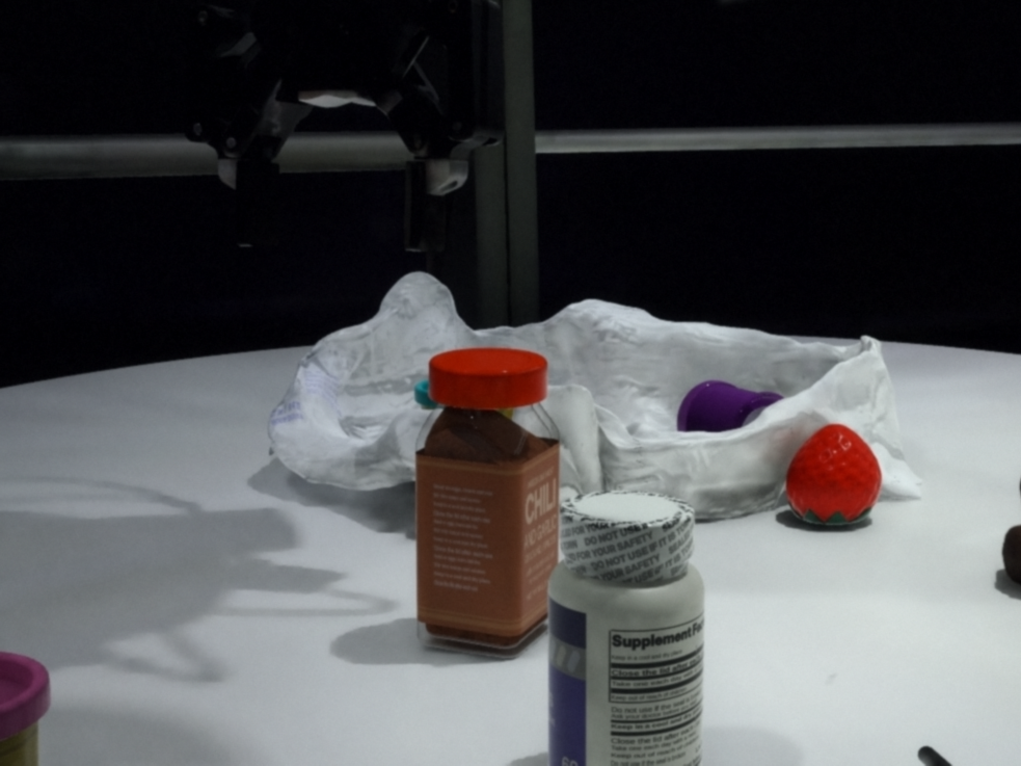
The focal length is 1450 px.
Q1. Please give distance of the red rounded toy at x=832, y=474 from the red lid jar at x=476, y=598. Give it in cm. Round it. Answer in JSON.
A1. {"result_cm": 22}

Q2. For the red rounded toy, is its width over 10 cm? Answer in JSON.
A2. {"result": false}

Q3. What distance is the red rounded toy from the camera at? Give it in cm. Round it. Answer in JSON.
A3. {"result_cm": 69}

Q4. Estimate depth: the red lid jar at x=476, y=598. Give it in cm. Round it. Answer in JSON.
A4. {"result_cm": 53}

